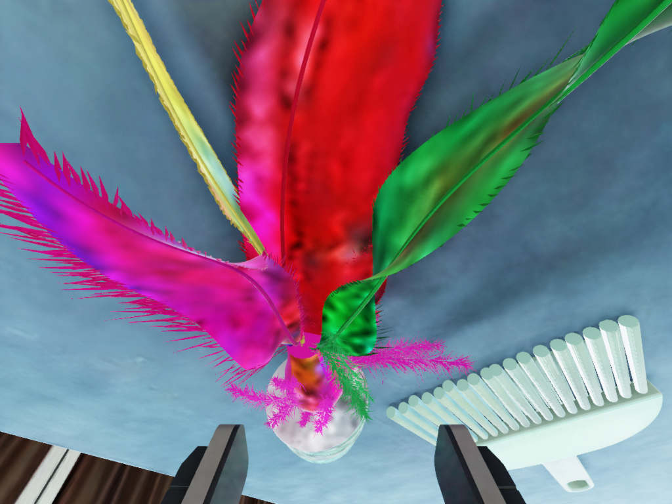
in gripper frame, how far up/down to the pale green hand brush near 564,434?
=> down 2.4 inches
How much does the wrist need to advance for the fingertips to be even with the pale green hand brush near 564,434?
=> around 2.0 inches
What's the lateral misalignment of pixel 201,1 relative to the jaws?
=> left 1.2 inches
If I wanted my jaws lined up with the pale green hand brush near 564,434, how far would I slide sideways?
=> right 5.0 inches
